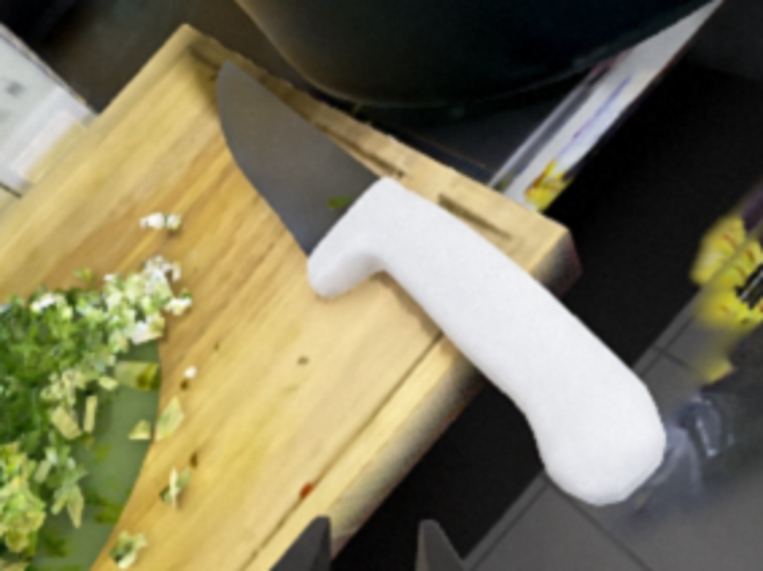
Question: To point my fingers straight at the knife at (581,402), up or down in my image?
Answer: Direction: up.

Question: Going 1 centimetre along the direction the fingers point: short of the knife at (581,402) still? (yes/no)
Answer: Yes.

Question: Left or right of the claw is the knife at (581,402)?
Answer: right

